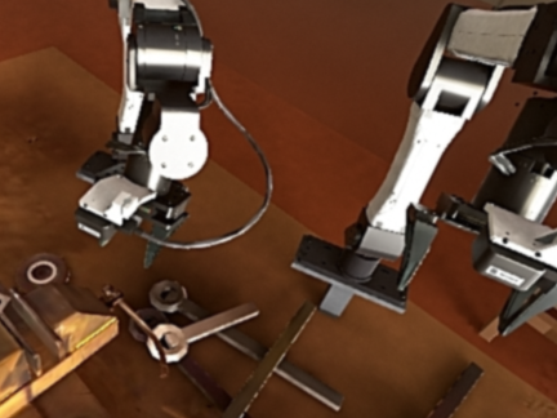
- How far from the camera would you say point column 441, row 102 is?
- ~67.7 cm
- How far from the camera would you say point column 272, row 151 is?
- ~131.4 cm
- How far from the camera would you say point column 522, row 71 is?
- ~44.0 cm
- How far from the camera would you say point column 66, row 382 is?
- ~62.9 cm
